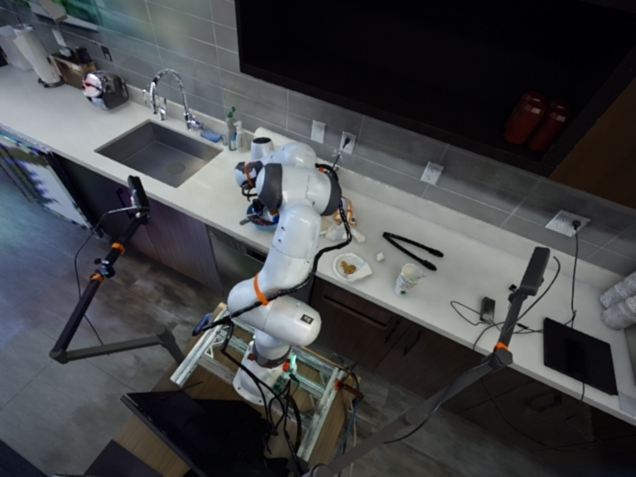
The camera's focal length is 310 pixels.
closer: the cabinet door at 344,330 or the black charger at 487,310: black charger
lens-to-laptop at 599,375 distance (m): 1.20
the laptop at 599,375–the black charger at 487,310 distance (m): 0.45
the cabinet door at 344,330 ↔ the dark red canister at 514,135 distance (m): 1.19
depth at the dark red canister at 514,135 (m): 0.97
